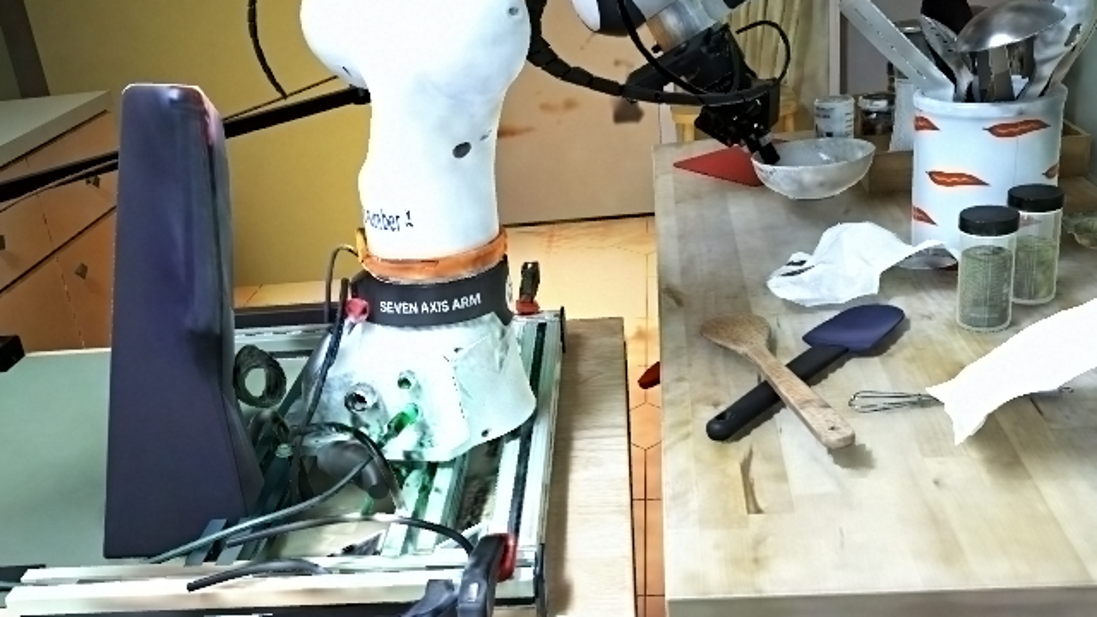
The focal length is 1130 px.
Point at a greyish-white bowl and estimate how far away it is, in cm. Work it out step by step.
Pixel: (787, 177)
Opposite edges: (754, 168), (869, 168)
Span in the image = 869 − 754 = 115 px
Physical span ≈ 13.0 cm
Distance = focal length × physical span ÷ span in the image = 1130 × 13.0 ÷ 115 = 127.7 cm
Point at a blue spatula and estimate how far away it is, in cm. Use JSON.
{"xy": [845, 340], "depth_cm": 101.6}
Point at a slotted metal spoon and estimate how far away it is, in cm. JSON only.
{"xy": [955, 60], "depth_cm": 106.3}
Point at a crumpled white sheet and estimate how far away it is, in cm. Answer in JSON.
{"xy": [832, 266], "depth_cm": 114.9}
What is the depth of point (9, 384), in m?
1.284
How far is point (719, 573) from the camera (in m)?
0.739
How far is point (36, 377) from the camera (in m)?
1.295
